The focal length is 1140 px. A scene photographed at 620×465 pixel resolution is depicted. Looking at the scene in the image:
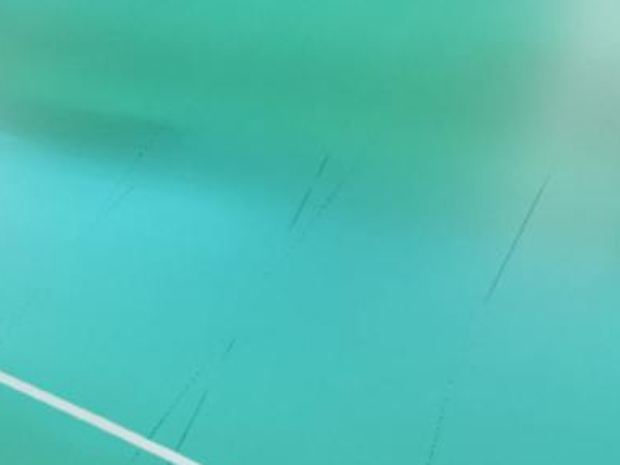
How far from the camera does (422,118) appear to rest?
168mm

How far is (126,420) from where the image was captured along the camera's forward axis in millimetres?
121

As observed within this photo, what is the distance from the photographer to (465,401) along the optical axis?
0.124 m

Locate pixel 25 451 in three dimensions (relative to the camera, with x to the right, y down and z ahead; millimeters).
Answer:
(-29, 22, 118)

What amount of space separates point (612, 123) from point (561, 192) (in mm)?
21

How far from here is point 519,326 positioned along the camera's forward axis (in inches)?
5.23

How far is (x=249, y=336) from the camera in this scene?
0.131 metres

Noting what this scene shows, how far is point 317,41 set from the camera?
18.6cm

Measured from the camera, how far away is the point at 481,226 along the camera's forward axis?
0.484ft

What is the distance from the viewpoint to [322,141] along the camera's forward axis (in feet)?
0.534

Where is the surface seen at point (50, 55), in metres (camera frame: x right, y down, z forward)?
(-0.041, -0.028, 0.181)

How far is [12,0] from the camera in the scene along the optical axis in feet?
0.641

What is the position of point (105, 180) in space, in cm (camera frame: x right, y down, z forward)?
(-2.8, -0.7, 15.5)
